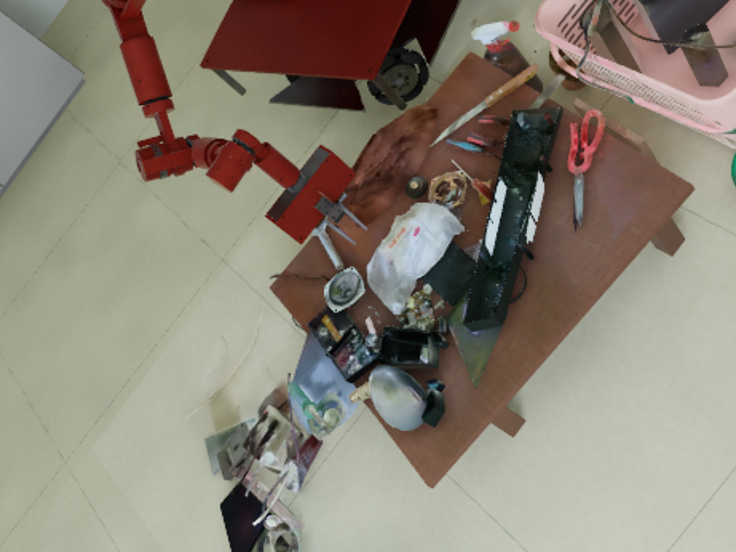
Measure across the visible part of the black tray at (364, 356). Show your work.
Physical size ~ 8.3 cm
Opposite edges: (325, 355), (360, 329)
Apparent size = sqrt((360 - 325)**2 + (355 - 329)**2) = 44 px
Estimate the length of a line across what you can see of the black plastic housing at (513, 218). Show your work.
Physical size ~ 8.6 cm
Opposite edges: (488, 212), (534, 223)
Apparent size = sqrt((534 - 488)**2 + (223 - 212)**2) = 47 px
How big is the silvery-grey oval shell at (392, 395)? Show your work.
Physical size ~ 14.4 cm
Opposite edges: (368, 381), (438, 422)
Apparent size = sqrt((438 - 368)**2 + (422 - 381)**2) = 81 px
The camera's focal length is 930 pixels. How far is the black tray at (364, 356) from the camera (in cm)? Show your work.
Depth = focal length * physical size / apparent size = 930 * 8.3 / 44 = 175.4 cm
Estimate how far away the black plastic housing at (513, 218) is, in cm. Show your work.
Depth = focal length * physical size / apparent size = 930 * 8.6 / 47 = 170.2 cm
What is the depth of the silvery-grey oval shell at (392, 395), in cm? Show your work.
Depth = focal length * physical size / apparent size = 930 * 14.4 / 81 = 165.3 cm
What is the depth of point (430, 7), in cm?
206.7
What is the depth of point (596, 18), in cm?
171.9
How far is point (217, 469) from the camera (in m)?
2.053
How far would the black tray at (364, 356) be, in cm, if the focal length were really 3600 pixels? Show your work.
Depth = focal length * physical size / apparent size = 3600 * 8.3 / 44 = 679.1 cm
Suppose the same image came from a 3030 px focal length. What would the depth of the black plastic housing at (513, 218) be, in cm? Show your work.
Depth = focal length * physical size / apparent size = 3030 * 8.6 / 47 = 554.4 cm
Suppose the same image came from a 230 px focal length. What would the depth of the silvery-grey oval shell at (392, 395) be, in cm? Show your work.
Depth = focal length * physical size / apparent size = 230 * 14.4 / 81 = 40.9 cm
